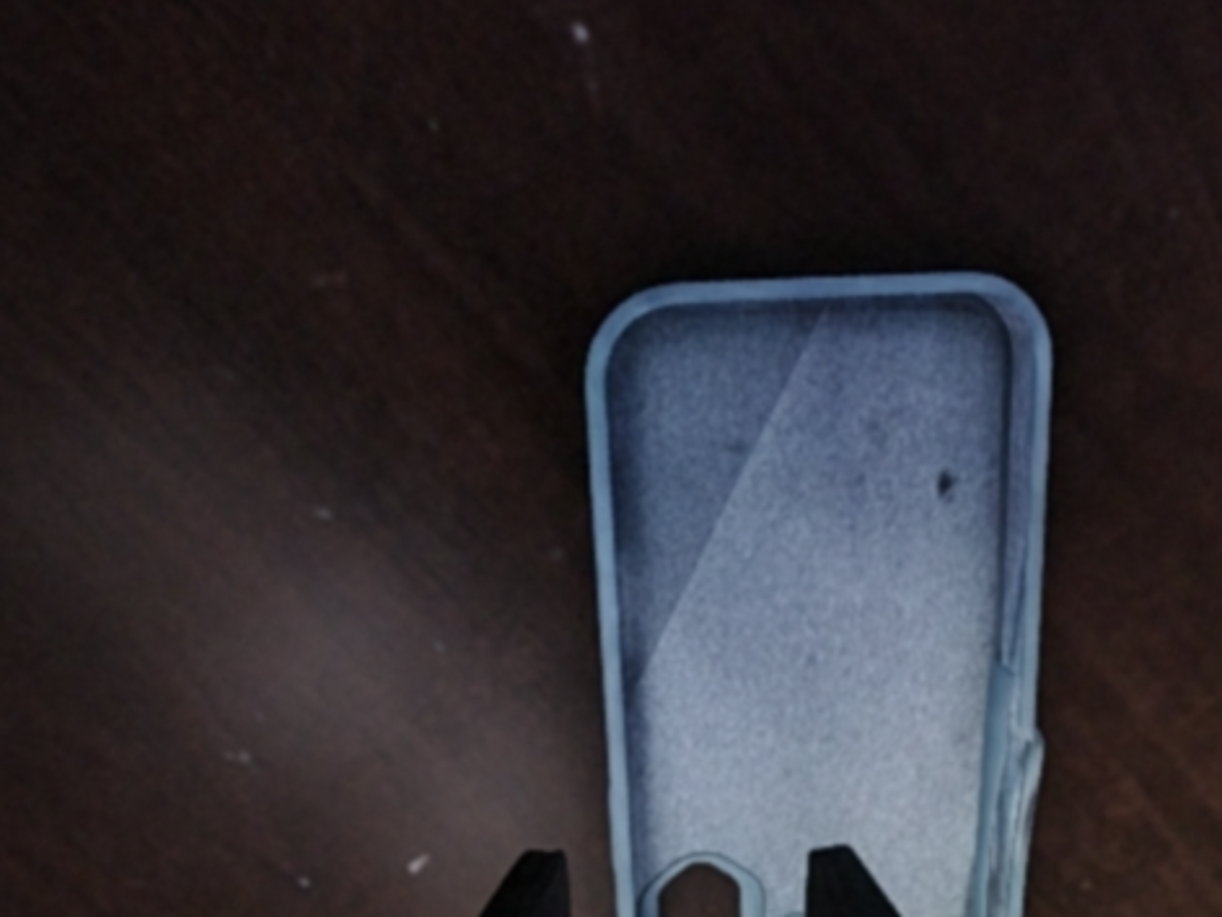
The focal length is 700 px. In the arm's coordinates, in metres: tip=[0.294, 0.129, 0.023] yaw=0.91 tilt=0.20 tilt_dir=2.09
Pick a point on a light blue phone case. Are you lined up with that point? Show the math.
Light blue phone case: at (775, 545)
Where the gripper would land: (669, 706)
Error right in the image: about 0.019 m
Error up in the image: about 0.029 m
Image right, in the arm's axes = (cos(yaw), sin(yaw)) = (cos(0.91), sin(0.91)) = (0.614, 0.790)
Image up, in the arm's axes = (-sin(yaw), cos(yaw)) = (-0.790, 0.614)
Move = error right * image right + error up * image up = 0.019 * (0.614, 0.790) + 0.029 * (-0.790, 0.614) = (-0.011, 0.033) m
Goal = tip + move = (0.294, 0.129) + (-0.011, 0.033) = (0.283, 0.162) m
Distance to move = sqrt((-0.011)^2 + 0.033^2) = 0.035 m
Lined up (within 0.02 m)? 0.035 >= 0.02, so no
